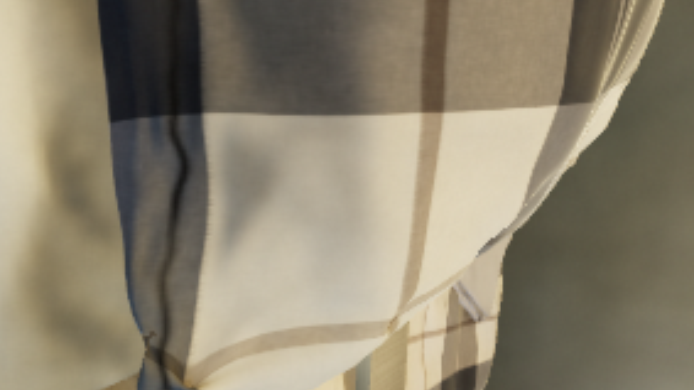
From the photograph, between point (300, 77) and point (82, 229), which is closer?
point (300, 77)

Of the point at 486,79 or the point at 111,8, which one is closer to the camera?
the point at 111,8

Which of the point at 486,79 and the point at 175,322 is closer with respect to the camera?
the point at 175,322

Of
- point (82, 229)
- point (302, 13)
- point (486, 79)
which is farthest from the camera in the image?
point (82, 229)

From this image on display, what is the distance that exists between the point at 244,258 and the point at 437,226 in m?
0.070

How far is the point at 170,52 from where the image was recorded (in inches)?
6.82

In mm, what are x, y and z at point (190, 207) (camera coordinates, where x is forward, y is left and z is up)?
(176, 48, -5)

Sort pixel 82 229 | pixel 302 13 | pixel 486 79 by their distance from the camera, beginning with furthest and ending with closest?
pixel 82 229, pixel 486 79, pixel 302 13

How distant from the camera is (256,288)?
0.179 metres

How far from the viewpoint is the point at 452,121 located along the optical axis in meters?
0.187

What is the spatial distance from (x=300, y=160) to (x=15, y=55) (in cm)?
9.3

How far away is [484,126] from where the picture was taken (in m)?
0.199

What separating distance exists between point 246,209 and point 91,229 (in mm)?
81

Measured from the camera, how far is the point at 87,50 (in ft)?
0.631

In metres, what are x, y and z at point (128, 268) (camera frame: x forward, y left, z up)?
(0.169, 0.065, -0.023)

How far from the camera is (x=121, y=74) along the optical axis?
0.176m

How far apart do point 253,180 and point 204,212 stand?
0.061 ft

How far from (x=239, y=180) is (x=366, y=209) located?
41 mm

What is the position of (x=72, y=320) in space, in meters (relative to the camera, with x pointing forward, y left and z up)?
(0.222, 0.108, -0.050)

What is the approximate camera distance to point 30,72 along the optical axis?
0.184m

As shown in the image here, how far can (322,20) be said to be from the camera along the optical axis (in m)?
0.168

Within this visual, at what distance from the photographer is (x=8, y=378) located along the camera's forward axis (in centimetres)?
20.4

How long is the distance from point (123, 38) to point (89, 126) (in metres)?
0.049
